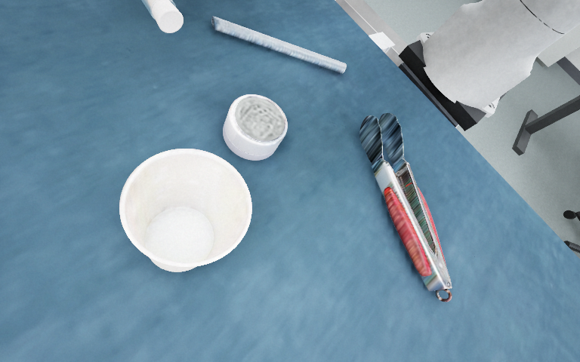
<question>What depth does the camera see the thin grey tube at pixel (319, 58) at?
1: 22.1 cm
2: 133.2 cm
3: 40.2 cm
4: 73.2 cm</question>
<answer>3</answer>
<question>What depth does the camera see the small white jar at pixel (261, 127) at?
1: 20.7 cm
2: 14.8 cm
3: 29.1 cm
4: 10.6 cm</question>
<answer>3</answer>
<question>What depth does the camera see the white paper cup at pixel (202, 222) at?
1: 44.2 cm
2: 25.7 cm
3: 76.0 cm
4: 130.7 cm</question>
<answer>2</answer>
<question>What depth does the camera see the white stopper at pixel (167, 24) at?
1: 13.8 cm
2: 40.8 cm
3: 23.7 cm</question>
<answer>3</answer>
<question>What depth does the camera see the spot at (436, 124) at?
1: 23.2 cm
2: 46.8 cm</question>
<answer>2</answer>
<question>What depth does the camera see the spot at (325, 87) at?
1: 27.8 cm
2: 40.1 cm
3: 19.2 cm
4: 13.3 cm</question>
<answer>2</answer>
